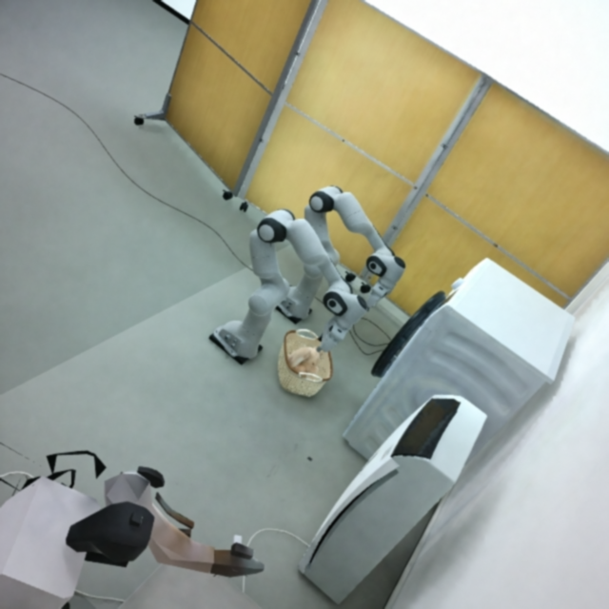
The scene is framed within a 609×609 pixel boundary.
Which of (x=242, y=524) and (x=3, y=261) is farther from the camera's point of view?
(x=3, y=261)

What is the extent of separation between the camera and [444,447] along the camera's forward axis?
1730 mm

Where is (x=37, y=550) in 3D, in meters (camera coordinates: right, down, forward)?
(-0.459, 0.423, 1.033)

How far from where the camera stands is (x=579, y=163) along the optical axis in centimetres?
277.5

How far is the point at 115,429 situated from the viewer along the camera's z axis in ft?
7.253

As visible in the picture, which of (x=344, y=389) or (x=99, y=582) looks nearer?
(x=99, y=582)

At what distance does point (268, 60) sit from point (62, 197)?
1.365 meters

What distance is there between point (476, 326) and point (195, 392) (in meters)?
1.164

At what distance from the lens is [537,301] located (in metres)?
2.521

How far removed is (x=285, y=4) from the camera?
3.237 m

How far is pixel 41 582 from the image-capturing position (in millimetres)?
1006

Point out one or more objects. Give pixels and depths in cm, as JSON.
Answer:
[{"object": "beige laundry basket", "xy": [294, 386], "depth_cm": 270.2}, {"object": "white air purifier", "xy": [343, 536], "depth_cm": 191.3}]

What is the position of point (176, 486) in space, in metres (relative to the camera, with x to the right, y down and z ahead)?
(-0.456, 0.649, 2.139)

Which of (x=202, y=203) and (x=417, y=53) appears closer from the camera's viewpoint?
(x=417, y=53)

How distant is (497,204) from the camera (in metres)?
3.048

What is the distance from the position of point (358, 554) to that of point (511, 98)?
2.161m

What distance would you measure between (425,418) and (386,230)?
1773 mm

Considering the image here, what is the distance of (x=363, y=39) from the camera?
10.069 ft
